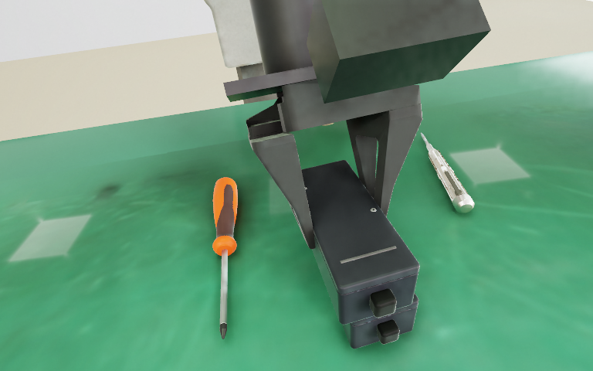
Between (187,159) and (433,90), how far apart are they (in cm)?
37.9

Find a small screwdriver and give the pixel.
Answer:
[448, 183]

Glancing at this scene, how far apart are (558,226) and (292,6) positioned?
26.7 centimetres

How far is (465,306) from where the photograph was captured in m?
0.213

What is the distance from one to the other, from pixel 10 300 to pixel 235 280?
188 millimetres

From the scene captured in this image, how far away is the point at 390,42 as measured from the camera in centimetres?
8.0

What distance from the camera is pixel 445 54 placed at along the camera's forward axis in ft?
0.295

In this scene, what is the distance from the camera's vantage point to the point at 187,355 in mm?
208

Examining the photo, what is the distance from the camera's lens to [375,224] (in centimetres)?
17.9

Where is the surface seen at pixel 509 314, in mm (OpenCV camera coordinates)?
(138, 83, 205)

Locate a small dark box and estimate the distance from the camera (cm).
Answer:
(399,296), 16.5 cm

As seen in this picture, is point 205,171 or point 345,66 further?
point 205,171

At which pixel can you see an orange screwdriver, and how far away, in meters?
[226,217], 0.282 meters

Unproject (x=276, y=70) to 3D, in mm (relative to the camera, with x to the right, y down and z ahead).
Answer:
(-10, -58, 161)

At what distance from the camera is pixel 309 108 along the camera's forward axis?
0.152 m

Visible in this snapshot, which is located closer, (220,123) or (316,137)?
(316,137)

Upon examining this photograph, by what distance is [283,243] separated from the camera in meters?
0.276

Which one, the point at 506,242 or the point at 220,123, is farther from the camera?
the point at 220,123

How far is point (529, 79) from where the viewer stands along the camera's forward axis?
0.481 meters

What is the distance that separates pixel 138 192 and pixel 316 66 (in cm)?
32.5
